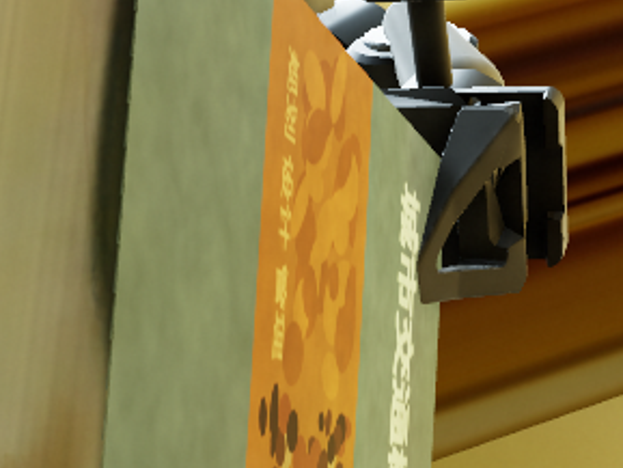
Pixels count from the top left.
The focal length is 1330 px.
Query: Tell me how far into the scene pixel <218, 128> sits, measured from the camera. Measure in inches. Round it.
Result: ~10 inches.
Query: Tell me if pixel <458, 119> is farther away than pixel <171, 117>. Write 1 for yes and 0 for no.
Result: 1
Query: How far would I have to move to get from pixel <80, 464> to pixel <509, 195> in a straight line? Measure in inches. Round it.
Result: ~11 inches.
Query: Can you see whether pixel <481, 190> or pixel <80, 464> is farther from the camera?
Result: Pixel <481, 190>.
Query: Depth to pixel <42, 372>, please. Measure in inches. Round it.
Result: ~9 inches.
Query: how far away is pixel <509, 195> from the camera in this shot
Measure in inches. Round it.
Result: ~18 inches.
